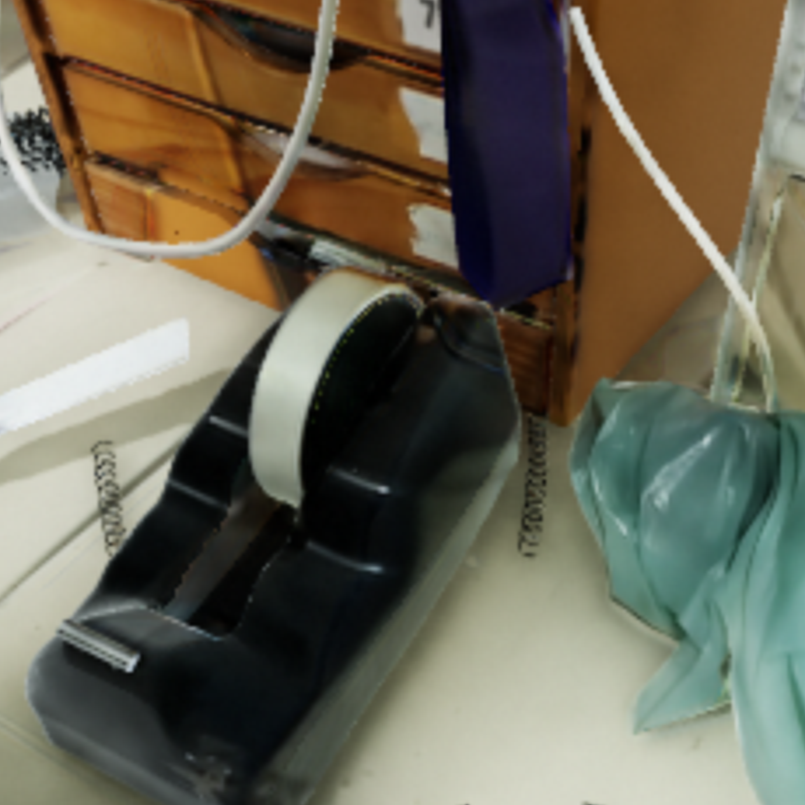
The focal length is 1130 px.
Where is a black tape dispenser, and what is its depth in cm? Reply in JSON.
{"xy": [190, 687], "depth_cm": 31.7}
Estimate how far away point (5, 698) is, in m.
0.389
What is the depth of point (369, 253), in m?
0.466
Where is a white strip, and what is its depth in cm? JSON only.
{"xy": [141, 358], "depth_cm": 43.7}
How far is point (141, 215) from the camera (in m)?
0.522
